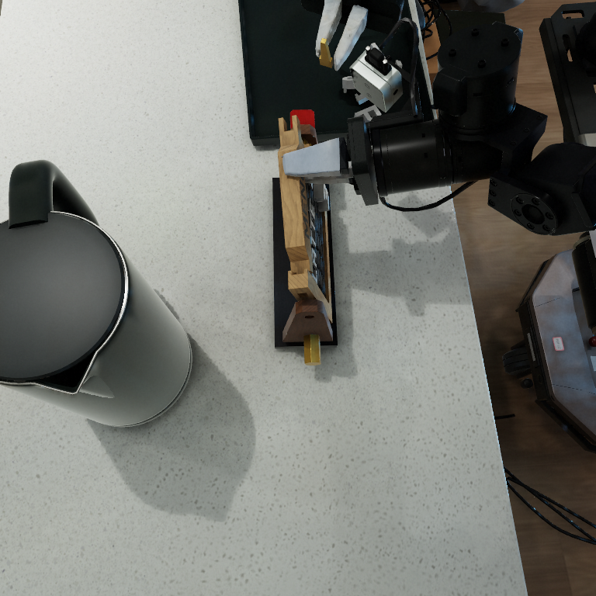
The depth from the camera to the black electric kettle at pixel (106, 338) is 36 cm.
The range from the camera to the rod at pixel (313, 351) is 55 cm.
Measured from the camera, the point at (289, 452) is 56 cm away.
